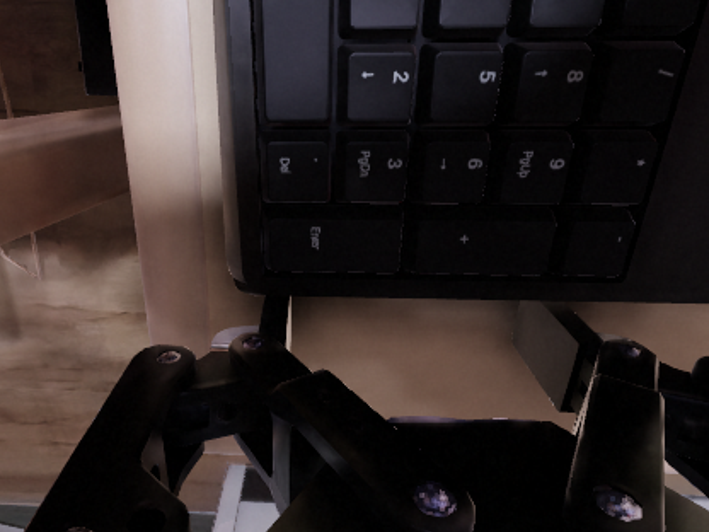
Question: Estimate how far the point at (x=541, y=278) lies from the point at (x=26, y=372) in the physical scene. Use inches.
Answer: Looks like 47.5 inches.

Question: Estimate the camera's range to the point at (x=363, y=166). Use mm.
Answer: I'd say 125 millimeters.

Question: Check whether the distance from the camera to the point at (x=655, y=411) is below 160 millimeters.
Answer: yes

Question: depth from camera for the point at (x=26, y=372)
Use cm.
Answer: Roughly 103.8 centimeters from the viewpoint.

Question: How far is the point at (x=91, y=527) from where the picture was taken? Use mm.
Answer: Looks like 65 millimeters.

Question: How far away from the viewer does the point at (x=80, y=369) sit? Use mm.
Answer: 1044 millimeters.

